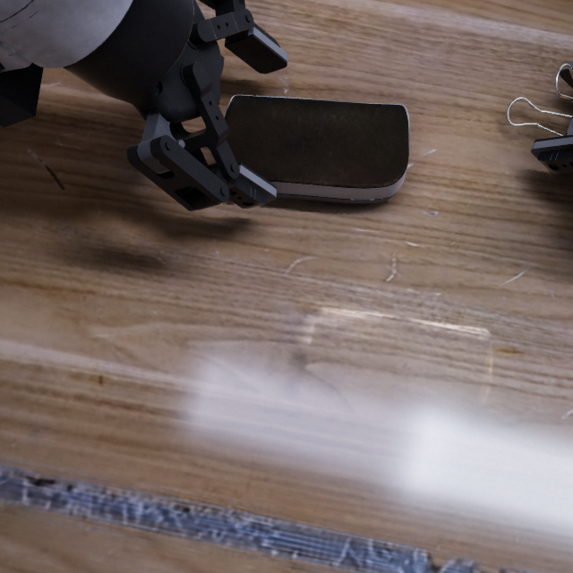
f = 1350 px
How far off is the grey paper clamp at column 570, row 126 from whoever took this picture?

0.82 meters

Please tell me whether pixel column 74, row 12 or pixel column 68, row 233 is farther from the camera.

Pixel column 68, row 233

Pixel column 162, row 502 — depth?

0.76 meters

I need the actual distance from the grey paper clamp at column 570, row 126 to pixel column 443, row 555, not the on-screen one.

0.27 meters

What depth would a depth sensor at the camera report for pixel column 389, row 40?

0.87 meters

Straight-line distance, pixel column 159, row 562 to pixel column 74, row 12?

0.30 meters

